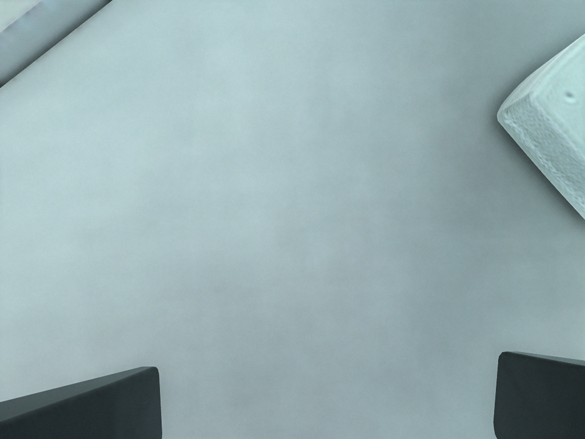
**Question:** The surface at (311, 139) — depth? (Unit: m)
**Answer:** 0.119

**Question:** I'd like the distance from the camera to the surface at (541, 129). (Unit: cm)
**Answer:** 10.2

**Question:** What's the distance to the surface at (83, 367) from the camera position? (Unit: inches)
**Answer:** 4.5

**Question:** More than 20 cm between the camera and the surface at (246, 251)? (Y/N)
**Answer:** N

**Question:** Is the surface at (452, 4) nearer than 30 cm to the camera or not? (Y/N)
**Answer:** Y

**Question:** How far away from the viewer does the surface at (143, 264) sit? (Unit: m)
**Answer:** 0.117

